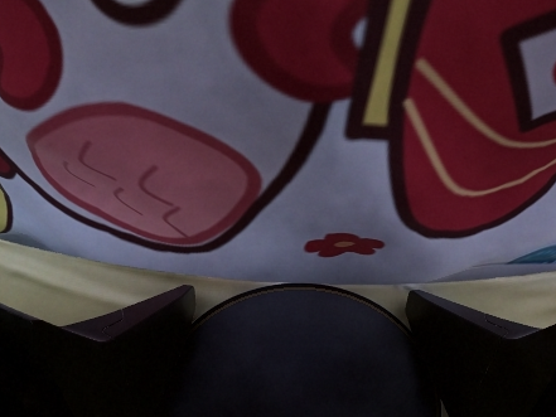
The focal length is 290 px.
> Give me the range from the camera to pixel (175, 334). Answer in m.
0.084 metres
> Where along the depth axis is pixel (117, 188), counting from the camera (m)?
0.090 metres
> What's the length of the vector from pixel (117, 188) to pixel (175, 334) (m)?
0.053 metres
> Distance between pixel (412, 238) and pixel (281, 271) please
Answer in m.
0.056 metres
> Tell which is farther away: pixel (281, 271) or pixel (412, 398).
pixel (281, 271)
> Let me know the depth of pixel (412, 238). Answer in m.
0.096 metres
